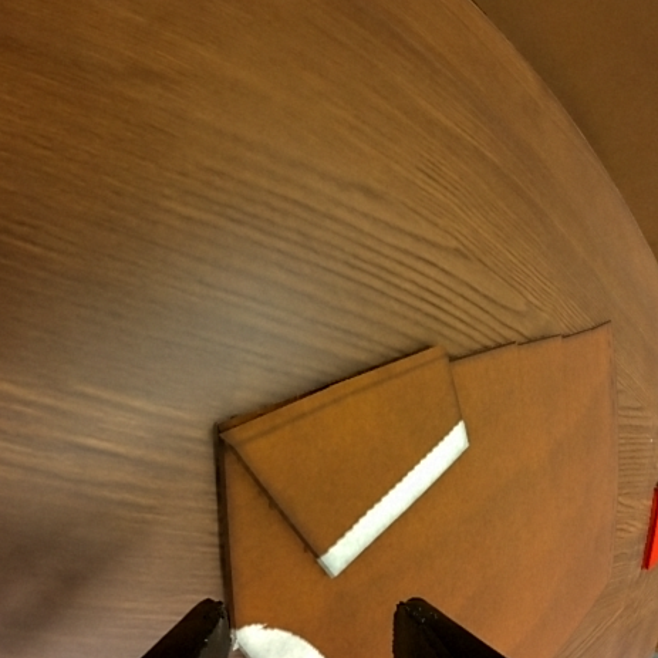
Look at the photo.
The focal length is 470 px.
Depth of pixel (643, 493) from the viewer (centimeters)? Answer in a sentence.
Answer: Pixel (643, 493) appears at a camera distance of 53.9cm.
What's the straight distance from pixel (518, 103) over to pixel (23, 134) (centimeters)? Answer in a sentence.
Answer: distance from pixel (518, 103) to pixel (23, 134) is roughly 36.3cm
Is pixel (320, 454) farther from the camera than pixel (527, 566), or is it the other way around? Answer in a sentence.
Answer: Checking pixel (320, 454) against pixel (527, 566), the farther from the camera turns out to be pixel (527, 566).
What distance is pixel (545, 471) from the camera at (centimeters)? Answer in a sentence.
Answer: The z-distance from the camera to pixel (545, 471) is 30.9cm.
